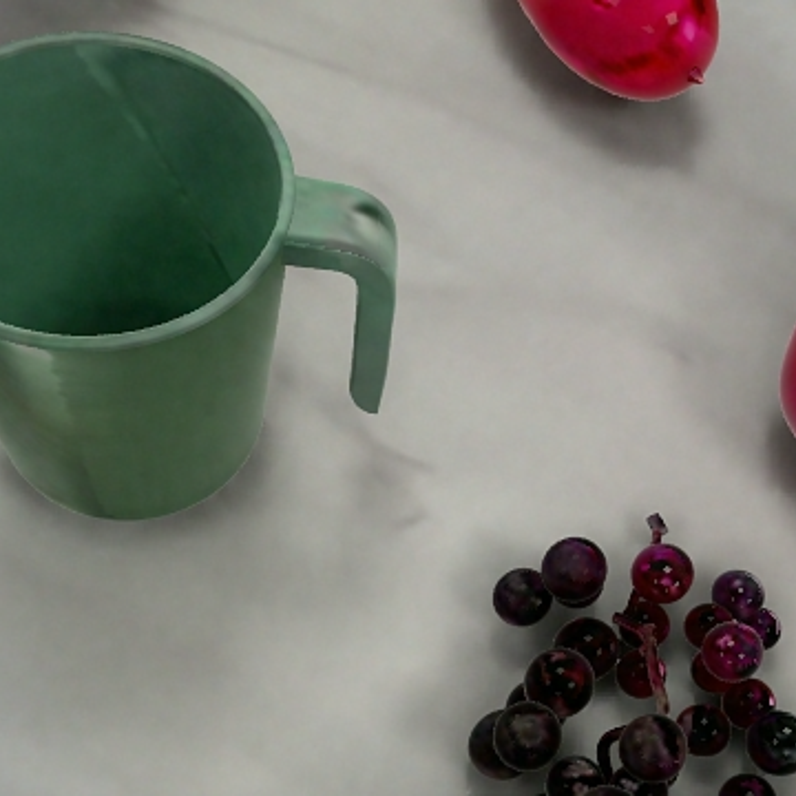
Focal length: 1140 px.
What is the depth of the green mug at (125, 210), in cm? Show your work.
Physical span ≈ 11.5 cm
Endpoints: (23, 37), (258, 435)
Apparent span = sqrt((258 - 23)^2 + (435 - 37)^2) = 462 px
Distance from the camera = focal length * physical span / apparent span = 1140 * 11.5 / 462 = 28.4 cm
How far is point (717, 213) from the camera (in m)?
0.424
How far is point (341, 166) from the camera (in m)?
0.403
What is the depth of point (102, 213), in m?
0.317
